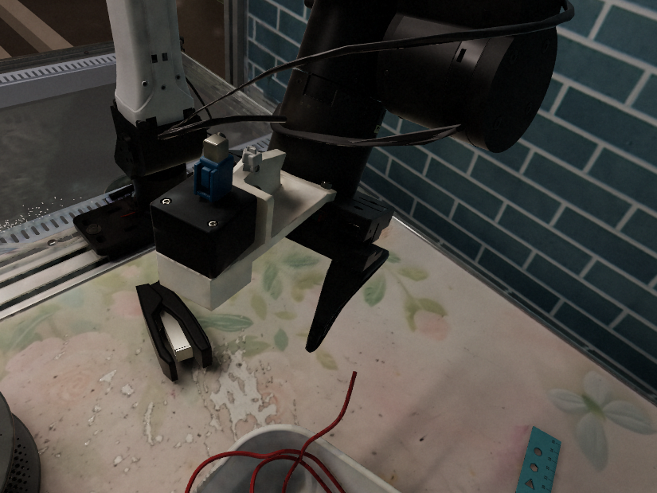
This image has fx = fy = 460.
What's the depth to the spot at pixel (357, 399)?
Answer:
around 46.3 cm
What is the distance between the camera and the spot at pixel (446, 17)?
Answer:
around 18.8 cm
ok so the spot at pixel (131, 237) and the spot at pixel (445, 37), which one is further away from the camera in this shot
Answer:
the spot at pixel (131, 237)
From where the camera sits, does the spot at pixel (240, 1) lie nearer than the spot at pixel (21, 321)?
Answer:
no
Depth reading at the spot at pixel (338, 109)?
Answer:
around 23.5 cm
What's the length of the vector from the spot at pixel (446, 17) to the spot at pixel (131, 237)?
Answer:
around 46.4 cm
